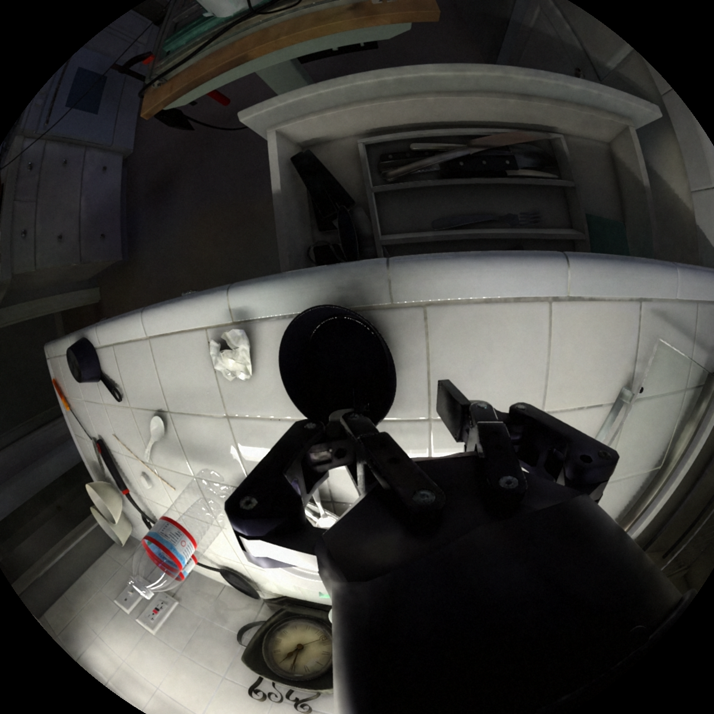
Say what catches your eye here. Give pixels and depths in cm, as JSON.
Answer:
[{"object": "black kitchen clock", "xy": [285, 655], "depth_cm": 28.1}]

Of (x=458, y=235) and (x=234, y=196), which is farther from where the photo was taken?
(x=234, y=196)

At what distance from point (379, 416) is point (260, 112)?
1.254 feet

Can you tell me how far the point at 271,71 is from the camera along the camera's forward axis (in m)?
0.358

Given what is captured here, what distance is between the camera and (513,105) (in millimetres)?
230

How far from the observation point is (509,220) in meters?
0.328

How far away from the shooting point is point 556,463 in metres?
0.098

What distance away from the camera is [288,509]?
6.8 centimetres

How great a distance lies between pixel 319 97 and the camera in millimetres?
245

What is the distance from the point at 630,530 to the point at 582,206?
17.76 inches

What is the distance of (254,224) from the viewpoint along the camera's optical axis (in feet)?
3.826

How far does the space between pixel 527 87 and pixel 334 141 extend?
29.3cm

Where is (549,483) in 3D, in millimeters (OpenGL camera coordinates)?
(62, -41, -71)

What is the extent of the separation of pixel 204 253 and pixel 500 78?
4.751 ft

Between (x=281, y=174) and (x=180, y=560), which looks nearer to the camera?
(x=180, y=560)

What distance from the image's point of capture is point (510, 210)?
12.77 inches

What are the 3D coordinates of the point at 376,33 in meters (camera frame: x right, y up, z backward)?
(0.032, 0.542, -0.254)

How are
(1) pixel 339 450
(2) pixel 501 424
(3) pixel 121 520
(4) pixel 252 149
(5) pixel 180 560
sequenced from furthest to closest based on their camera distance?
(4) pixel 252 149
(3) pixel 121 520
(5) pixel 180 560
(1) pixel 339 450
(2) pixel 501 424
